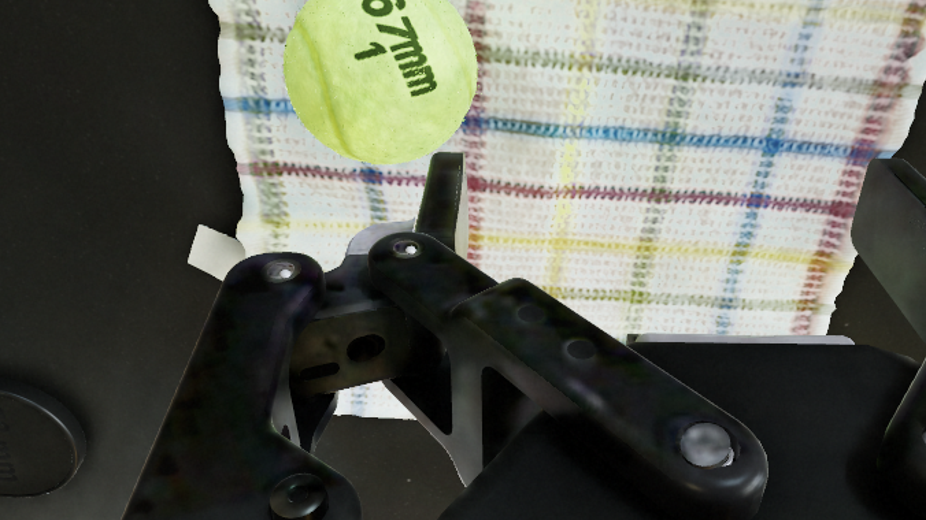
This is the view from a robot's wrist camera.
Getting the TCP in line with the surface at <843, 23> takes 4 inches to the right and 0 inches up.
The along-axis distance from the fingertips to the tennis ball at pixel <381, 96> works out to 2 inches.
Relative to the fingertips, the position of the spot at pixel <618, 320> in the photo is lower.
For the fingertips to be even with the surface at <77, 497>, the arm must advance 5 inches.
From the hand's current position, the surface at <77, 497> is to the left.
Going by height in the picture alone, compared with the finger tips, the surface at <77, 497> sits lower.
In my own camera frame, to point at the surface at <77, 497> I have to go down.
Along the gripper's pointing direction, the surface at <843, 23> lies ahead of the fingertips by 5 inches.
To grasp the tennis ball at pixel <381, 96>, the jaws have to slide left.
